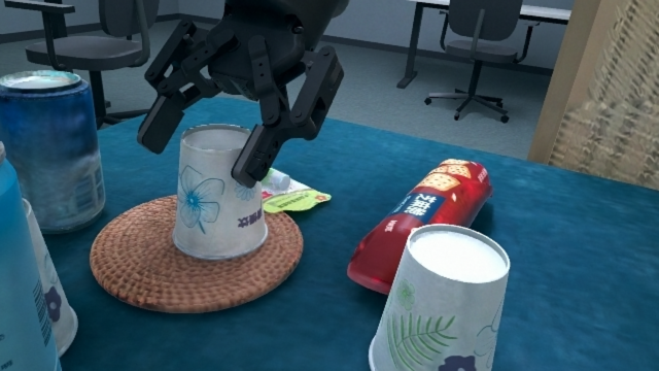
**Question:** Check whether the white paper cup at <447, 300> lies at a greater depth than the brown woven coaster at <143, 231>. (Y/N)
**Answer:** N

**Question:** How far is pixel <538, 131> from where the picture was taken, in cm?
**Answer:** 60cm

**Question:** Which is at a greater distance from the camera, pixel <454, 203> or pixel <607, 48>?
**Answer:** pixel <607, 48>

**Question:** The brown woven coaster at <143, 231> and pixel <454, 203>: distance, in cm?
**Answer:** 24cm

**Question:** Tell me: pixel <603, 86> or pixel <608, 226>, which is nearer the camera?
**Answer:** pixel <608, 226>

